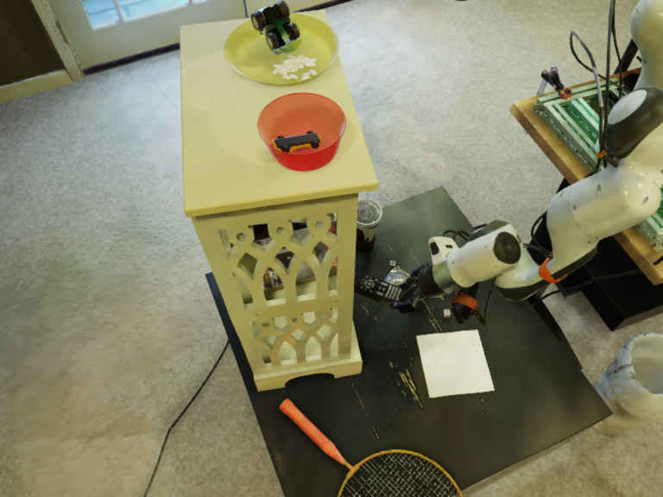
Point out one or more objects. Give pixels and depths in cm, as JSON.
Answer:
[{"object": "small toy car", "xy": [280, 141], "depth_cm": 69.7}, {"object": "yellow plate", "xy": [255, 55], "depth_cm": 83.6}, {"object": "paper", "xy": [457, 349], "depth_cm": 133.4}, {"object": "red bowl", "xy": [270, 124], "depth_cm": 71.5}]

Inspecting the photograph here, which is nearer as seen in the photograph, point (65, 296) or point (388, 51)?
point (65, 296)

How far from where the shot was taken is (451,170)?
2.204m

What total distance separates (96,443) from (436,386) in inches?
42.38

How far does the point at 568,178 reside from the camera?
1.279 meters

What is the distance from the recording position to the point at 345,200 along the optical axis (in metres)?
0.726

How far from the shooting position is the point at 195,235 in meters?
2.026

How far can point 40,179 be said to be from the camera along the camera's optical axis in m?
2.200

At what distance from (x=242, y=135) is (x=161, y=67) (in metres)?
2.157

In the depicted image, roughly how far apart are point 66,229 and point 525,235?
1.836 meters

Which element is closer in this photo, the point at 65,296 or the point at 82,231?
the point at 65,296

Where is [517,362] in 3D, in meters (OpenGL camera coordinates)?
(0.480, -0.295, -1.314)

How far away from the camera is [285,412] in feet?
4.012

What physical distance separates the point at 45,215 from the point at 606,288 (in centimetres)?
214.6

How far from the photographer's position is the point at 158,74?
101.56 inches

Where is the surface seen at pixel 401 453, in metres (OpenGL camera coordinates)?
(0.164, -0.477, -1.185)

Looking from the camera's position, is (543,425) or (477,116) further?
(477,116)

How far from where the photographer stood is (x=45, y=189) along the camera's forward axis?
85.31 inches
